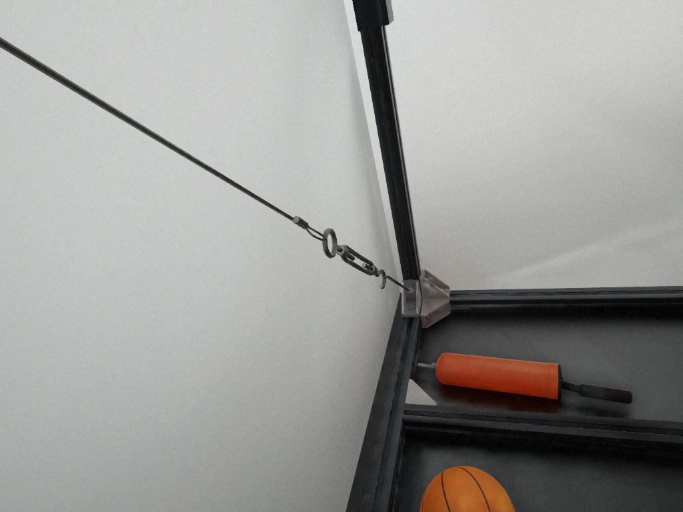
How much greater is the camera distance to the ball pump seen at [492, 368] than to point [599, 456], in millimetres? 62 mm, approximately.
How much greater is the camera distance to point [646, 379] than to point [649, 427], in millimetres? 58 mm, approximately.
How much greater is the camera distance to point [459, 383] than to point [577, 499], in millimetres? 95 mm, approximately.
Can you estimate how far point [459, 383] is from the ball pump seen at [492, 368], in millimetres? Approximately 34 mm.
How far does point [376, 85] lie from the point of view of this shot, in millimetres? Point [376, 85] sits about 406 mm away.
